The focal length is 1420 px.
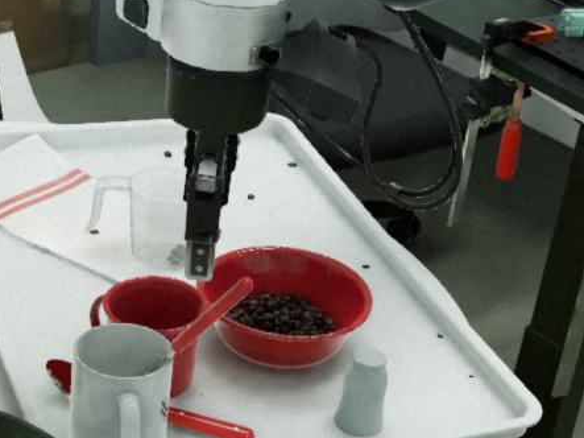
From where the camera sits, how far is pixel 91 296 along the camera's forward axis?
1.381 m

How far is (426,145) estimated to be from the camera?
2583 mm

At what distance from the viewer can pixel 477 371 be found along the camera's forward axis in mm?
1339

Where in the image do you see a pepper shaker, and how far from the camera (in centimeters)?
[352,410], 122.4 centimeters

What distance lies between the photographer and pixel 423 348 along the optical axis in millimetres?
1368

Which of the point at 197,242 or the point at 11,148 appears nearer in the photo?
the point at 197,242

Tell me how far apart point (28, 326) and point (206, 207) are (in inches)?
14.86

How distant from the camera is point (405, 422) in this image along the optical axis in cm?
125.8

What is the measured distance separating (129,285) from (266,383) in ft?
0.502

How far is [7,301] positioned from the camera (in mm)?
1355

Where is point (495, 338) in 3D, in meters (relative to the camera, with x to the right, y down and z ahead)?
(0.398, 0.234, 2.788)

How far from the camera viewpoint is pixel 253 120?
102.1 centimetres

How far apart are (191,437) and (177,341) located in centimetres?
12.0

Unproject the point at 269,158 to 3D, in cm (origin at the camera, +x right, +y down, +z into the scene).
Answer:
(-2.7, -7.2, 169.7)

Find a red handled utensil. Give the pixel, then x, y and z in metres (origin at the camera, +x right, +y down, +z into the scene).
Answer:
(206, 321), at (-0.067, 0.080, 1.109)

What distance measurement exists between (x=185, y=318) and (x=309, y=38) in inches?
13.31

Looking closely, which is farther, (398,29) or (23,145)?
(398,29)

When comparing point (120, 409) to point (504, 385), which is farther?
point (504, 385)

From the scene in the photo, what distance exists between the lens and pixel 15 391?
1190 millimetres
